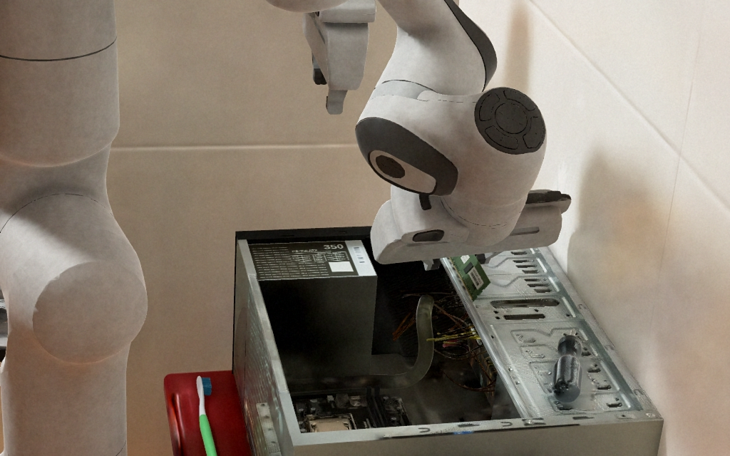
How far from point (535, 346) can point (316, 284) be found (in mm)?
256

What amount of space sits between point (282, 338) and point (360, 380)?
0.353 ft

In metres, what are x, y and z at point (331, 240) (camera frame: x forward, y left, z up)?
(1.602, 0.037, -0.014)

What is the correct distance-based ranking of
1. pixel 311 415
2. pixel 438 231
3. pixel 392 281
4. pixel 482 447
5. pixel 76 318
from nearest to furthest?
1. pixel 76 318
2. pixel 482 447
3. pixel 438 231
4. pixel 311 415
5. pixel 392 281

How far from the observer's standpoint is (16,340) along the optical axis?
1.165 metres

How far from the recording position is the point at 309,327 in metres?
1.564

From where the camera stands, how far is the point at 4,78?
1084 millimetres

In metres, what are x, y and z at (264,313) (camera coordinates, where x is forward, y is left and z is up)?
(1.438, 0.102, -0.087)

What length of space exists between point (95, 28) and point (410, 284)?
2.231 feet

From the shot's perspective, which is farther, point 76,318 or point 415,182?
point 415,182

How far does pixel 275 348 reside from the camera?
54.38 inches

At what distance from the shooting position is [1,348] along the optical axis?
5.474 ft

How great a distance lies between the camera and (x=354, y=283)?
155.1 centimetres

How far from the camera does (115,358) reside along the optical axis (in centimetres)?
119.3

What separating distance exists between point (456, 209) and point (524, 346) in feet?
0.529

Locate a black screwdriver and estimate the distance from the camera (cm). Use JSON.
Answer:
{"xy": [566, 382], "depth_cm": 133.3}

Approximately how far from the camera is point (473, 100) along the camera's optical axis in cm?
130.7

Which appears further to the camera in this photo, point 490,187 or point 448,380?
point 448,380
